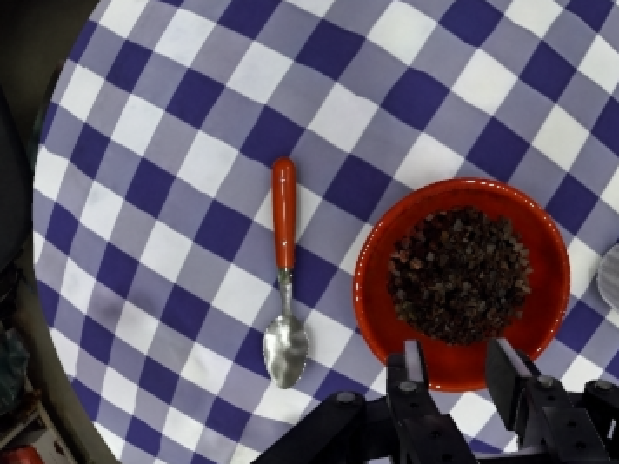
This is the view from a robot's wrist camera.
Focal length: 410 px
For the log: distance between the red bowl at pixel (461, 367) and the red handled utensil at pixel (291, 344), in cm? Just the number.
14.8

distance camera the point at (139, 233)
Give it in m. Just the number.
0.366

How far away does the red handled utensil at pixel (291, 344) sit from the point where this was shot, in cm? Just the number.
35.4

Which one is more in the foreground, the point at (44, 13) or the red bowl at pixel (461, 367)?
red bowl at pixel (461, 367)

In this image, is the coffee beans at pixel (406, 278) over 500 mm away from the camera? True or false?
false

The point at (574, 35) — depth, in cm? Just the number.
28.0

